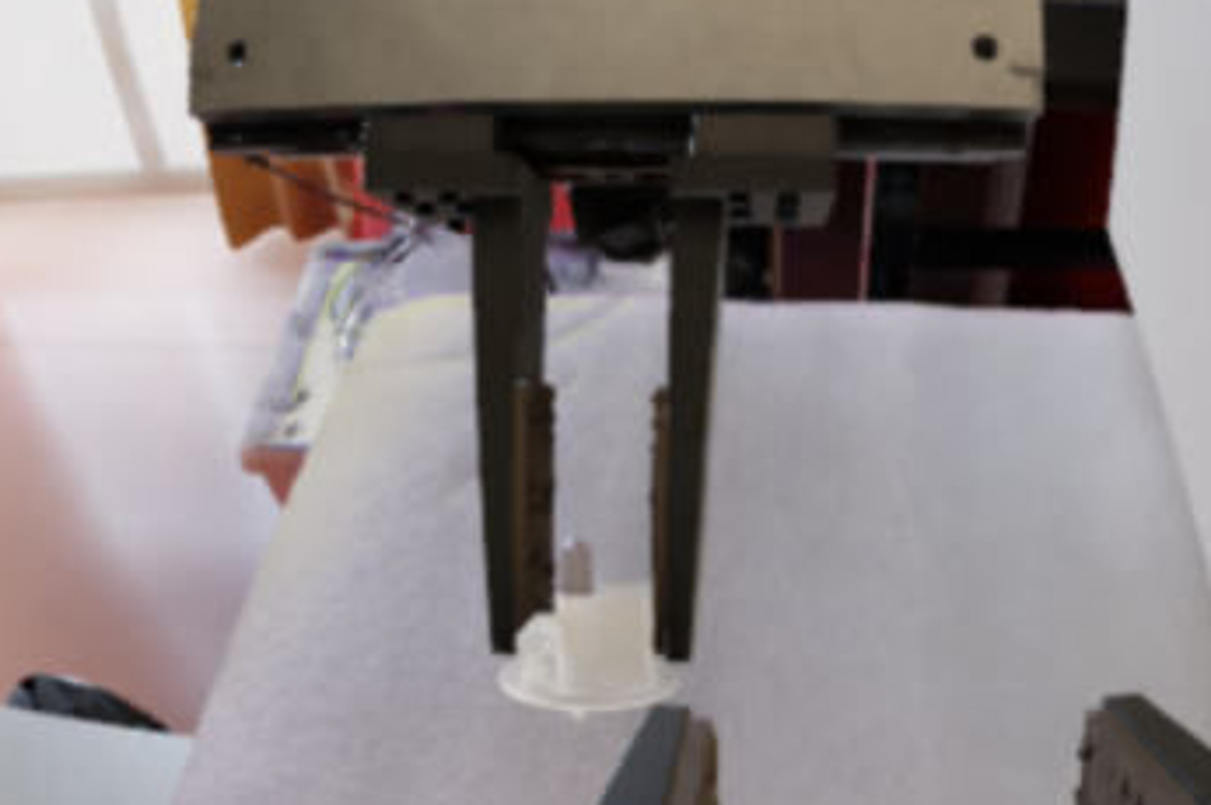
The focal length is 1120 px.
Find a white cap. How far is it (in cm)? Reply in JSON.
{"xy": [621, 666], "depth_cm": 17.0}
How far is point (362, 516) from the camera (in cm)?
28.9
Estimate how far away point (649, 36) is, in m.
0.178
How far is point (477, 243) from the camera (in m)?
0.184
